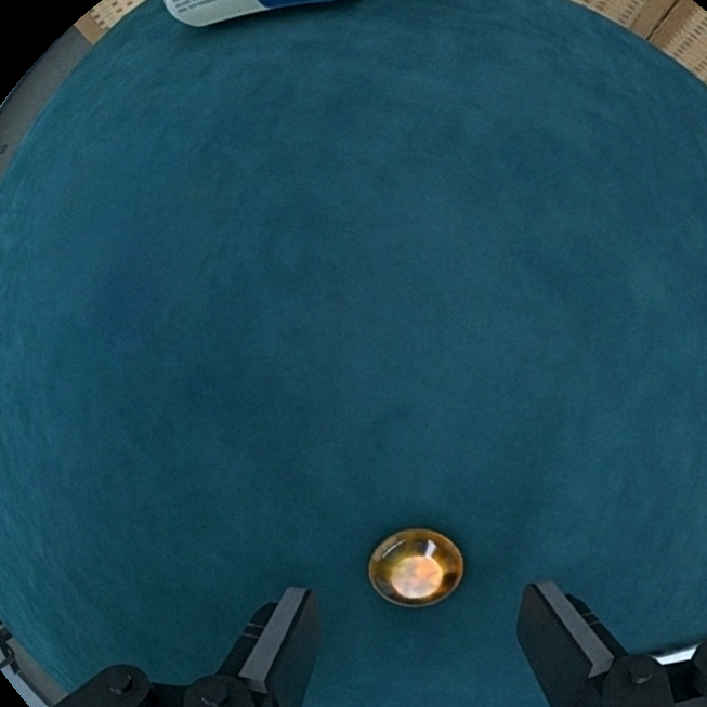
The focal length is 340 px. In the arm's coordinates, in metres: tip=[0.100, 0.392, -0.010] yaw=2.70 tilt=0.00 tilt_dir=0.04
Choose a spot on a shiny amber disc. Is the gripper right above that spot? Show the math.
Shiny amber disc: pixel (409, 580)
Going straight down, the gripper lands at: (418, 587)
Error right in the image ≈ -0.003 m
Error up in the image ≈ 0.003 m
Image right, in the arm's axes = (cos(yaw), sin(yaw)) = (cos(2.70), sin(2.70)) = (-0.904, 0.427)
Image up, in the arm's axes = (-sin(yaw), cos(yaw)) = (-0.427, -0.904)
Move = error right × image right + error up × image up = -0.003 × (-0.904, 0.427) + 0.003 × (-0.427, -0.904) = (0.001, -0.004) m
New position = tip + move = (0.100, 0.392) + (0.001, -0.004) = (0.101, 0.388) m
Length of the move = √(0.001² + (-0.004)²) = 0.004 m
Lined up (within 0.02 m)? 0.004 < 0.02, so yes
